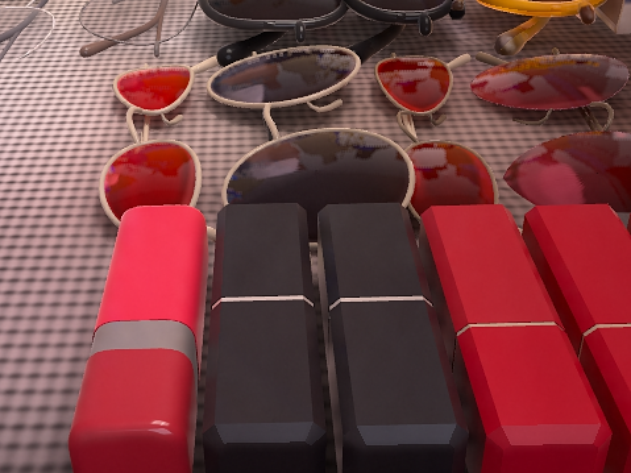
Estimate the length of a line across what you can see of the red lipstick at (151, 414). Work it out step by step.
Real span: about 2.3 cm
Opposite edges: (73, 414), (196, 414)
Apparent span = 196 - 73 = 123 px
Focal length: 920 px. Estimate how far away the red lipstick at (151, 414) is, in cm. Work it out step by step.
Depth = focal length * real span / apparent span = 920 * 2.3 / 123 = 17.2 cm
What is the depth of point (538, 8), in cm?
33.5
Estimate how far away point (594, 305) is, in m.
0.177
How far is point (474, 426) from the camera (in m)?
0.160
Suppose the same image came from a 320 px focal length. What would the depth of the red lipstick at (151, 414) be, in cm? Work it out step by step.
Depth = focal length * real span / apparent span = 320 * 2.3 / 123 = 6.0 cm
